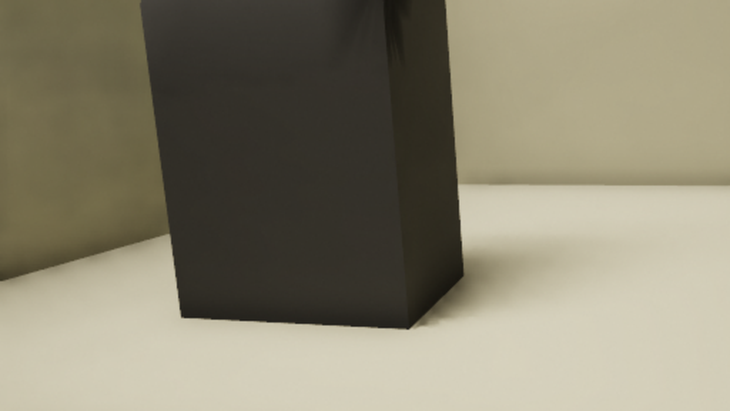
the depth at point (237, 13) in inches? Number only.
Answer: 6.4
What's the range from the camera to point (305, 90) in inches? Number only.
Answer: 6.3
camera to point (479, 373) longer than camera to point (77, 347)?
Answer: No
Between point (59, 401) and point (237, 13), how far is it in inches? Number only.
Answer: 3.3
